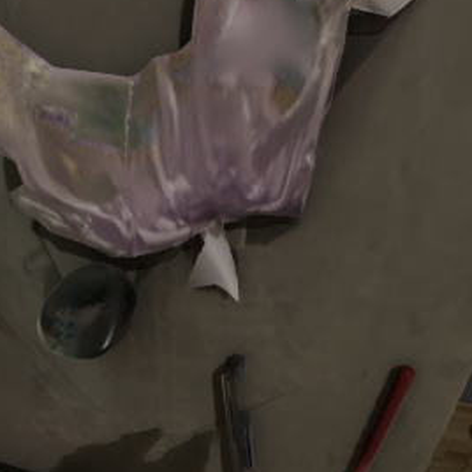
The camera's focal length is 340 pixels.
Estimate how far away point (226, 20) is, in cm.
12.2
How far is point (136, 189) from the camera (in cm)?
14.6
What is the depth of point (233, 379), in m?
0.215
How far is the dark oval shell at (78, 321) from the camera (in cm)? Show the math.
True size ~ 5.7 cm
Edges: (50, 350), (126, 274)
Size in the image = sqrt((126 - 50)**2 + (350 - 274)**2) = 107 px
Distance from the camera = focal length * true size / size in the image = 340 * 5.7 / 107 = 18.1 cm
